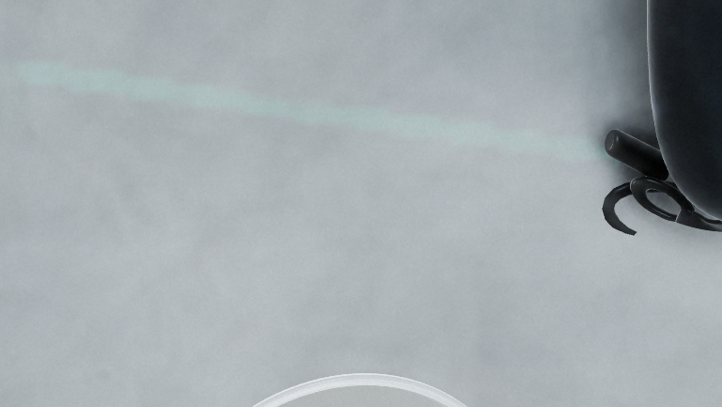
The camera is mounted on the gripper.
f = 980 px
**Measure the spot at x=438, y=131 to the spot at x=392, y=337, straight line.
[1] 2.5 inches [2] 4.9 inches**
1

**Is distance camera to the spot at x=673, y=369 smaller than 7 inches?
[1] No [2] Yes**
1

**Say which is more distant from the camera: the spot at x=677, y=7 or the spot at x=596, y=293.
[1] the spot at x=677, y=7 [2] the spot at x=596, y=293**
2

